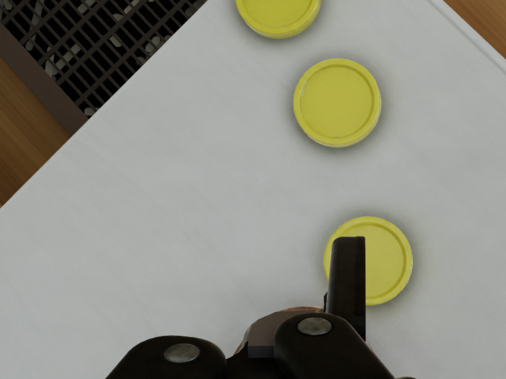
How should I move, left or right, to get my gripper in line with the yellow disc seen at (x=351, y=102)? left
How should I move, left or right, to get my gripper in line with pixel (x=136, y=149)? left
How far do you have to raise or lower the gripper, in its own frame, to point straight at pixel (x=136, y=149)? 2.3 centimeters down
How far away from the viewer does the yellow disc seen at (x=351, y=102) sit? approx. 31.1 centimeters
